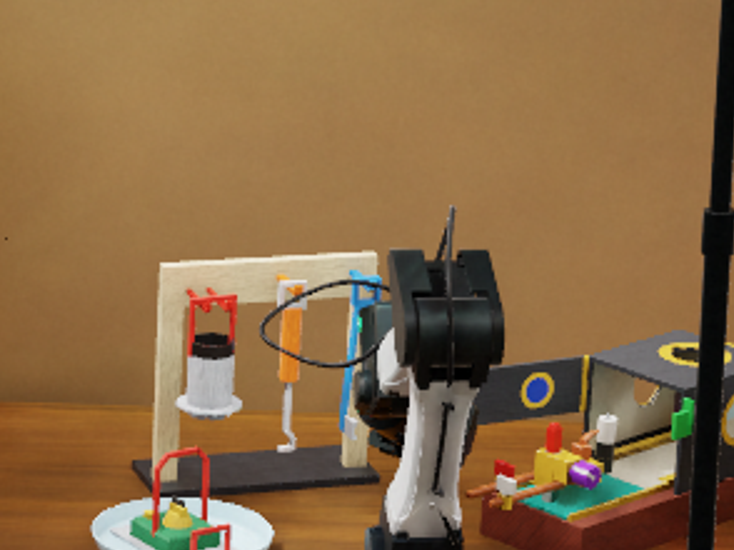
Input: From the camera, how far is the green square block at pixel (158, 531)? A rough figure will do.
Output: 4.0 m
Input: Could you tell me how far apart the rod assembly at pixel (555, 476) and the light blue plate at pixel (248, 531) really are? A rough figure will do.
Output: 0.3 m
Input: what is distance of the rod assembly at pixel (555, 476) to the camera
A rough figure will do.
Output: 4.0 m
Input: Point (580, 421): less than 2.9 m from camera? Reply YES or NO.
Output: NO
